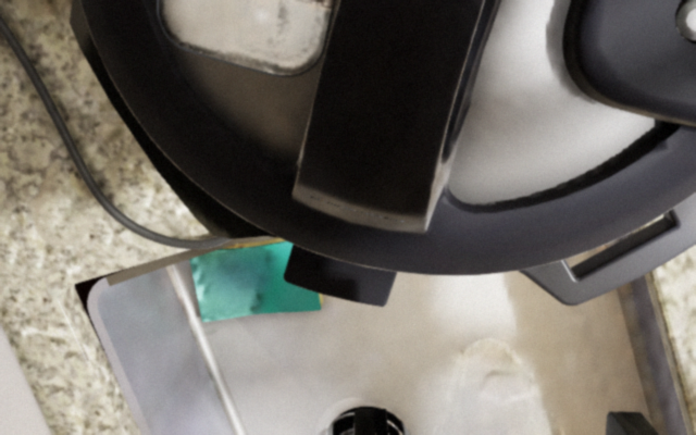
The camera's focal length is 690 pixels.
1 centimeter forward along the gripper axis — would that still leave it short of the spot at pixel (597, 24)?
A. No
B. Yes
B
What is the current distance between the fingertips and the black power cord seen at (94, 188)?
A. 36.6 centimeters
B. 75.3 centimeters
A
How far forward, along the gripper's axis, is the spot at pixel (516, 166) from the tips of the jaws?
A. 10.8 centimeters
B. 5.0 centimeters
B
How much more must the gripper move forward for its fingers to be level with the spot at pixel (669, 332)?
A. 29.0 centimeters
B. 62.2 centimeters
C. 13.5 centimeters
A
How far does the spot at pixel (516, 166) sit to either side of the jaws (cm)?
right: 1.5 centimeters
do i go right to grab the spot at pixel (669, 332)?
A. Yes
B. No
A
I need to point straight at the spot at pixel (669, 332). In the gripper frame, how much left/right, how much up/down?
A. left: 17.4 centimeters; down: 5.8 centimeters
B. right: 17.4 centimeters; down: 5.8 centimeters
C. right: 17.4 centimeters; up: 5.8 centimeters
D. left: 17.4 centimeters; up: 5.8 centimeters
B
